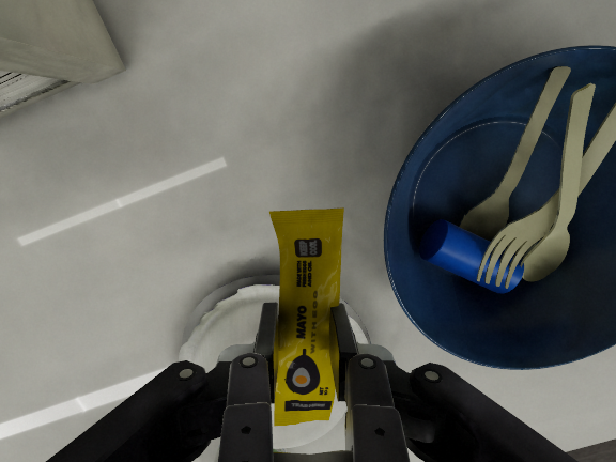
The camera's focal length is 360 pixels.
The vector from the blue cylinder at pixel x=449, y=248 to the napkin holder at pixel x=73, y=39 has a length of 24 cm.
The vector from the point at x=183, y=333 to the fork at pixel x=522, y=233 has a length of 25 cm.
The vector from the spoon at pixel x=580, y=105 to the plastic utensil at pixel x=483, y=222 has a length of 11 cm.
